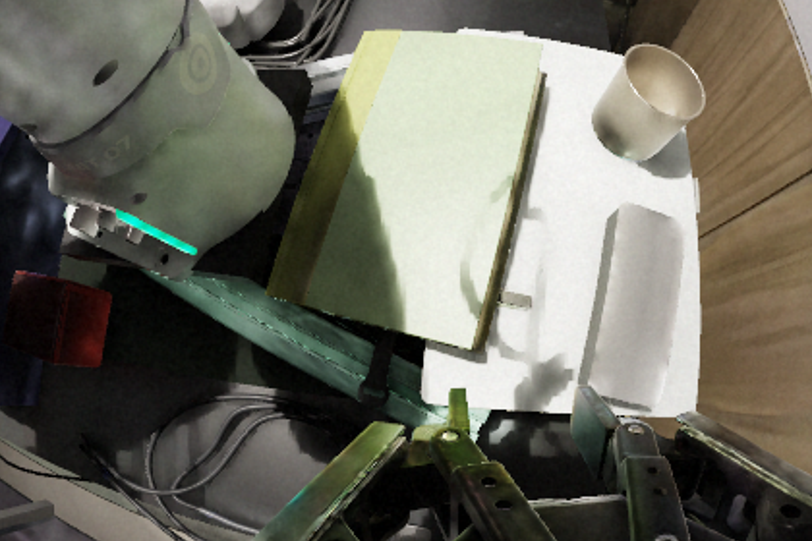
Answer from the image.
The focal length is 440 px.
forward reach from the gripper tips to the grey rectangular block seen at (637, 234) - 11.1 centimeters.
TCP delta to the metal cylindrical container seen at (650, 85) - Right: 13.0 centimeters, up: 18.1 centimeters and forward: 15.5 centimeters.
TCP lateral offset to the red box seen at (74, 310) - Left: 34.3 centimeters.
nearest fingertip candidate the green book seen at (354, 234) vs the point at (107, 138) - The green book.
